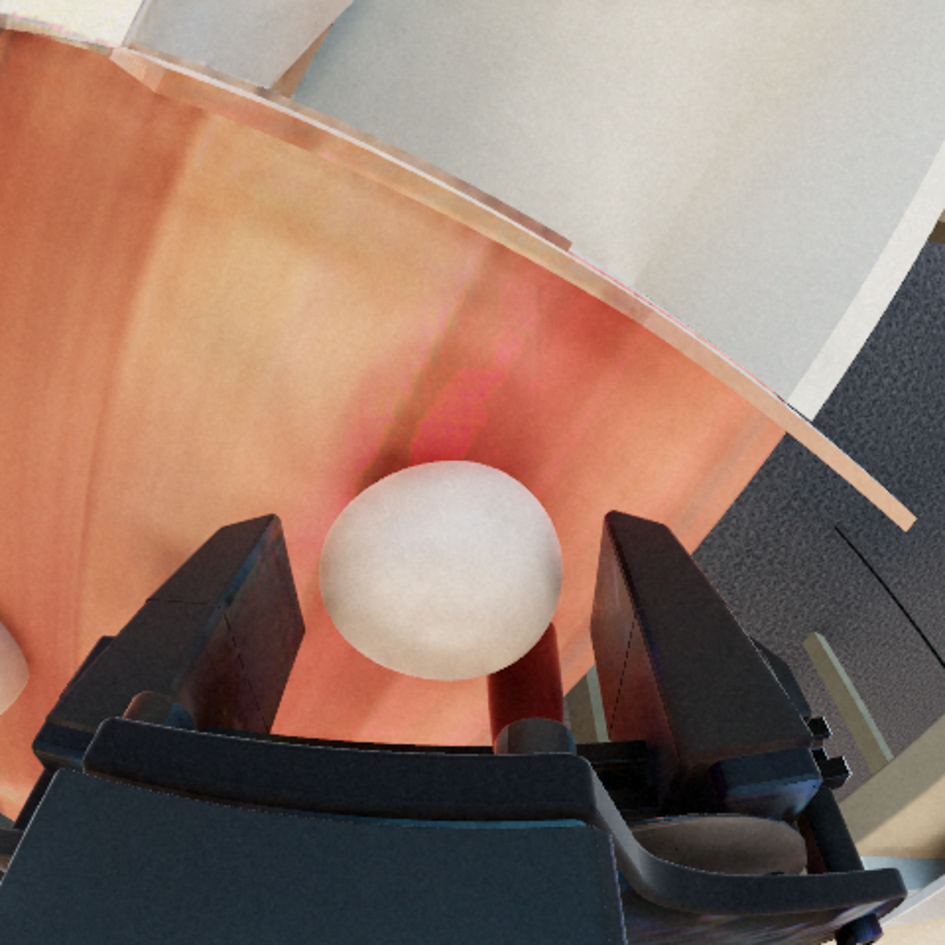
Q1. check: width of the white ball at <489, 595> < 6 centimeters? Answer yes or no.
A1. Yes

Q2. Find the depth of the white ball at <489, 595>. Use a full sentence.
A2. The distance between the lens and the white ball at <489, 595> is 8.4 centimeters.

